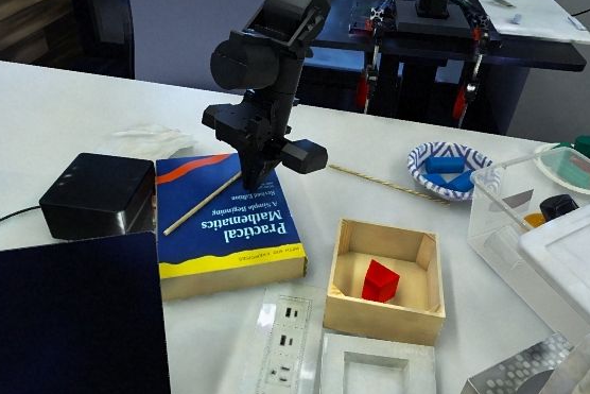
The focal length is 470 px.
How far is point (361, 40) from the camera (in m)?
0.932
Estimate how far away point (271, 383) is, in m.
0.506
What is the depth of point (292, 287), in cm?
61.1
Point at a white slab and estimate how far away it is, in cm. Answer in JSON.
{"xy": [555, 20], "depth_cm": 105.0}
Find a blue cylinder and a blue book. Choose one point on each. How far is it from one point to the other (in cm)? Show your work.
Blue cylinder: at (437, 161), depth ≈ 80.4 cm
Blue book: at (256, 237), depth ≈ 62.1 cm
Gap across the image ≈ 30.8 cm
Depth gap = 80.4 − 62.1 = 18.3 cm
Distance = √(gap across the image² + depth gap²) = √(30.8² + 18.3²) = 35.8 cm
